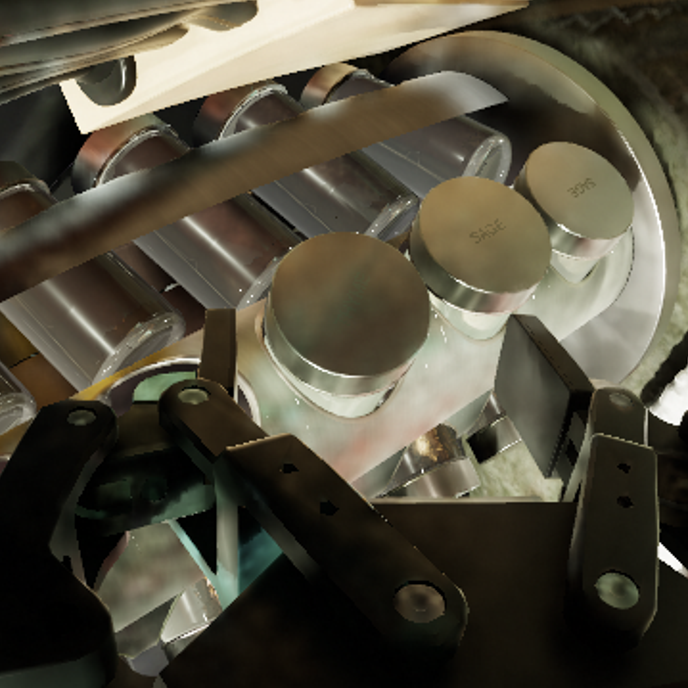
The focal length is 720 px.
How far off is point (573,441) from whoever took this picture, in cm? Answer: About 13.5 cm.
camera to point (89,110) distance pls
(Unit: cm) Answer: Looks like 18.1 cm.
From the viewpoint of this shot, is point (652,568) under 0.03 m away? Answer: No.
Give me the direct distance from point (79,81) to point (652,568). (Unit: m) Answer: The distance is about 0.170 m.
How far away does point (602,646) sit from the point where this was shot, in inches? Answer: The depth is 3.0 in.
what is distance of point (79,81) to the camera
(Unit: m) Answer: 0.172 m from the camera.
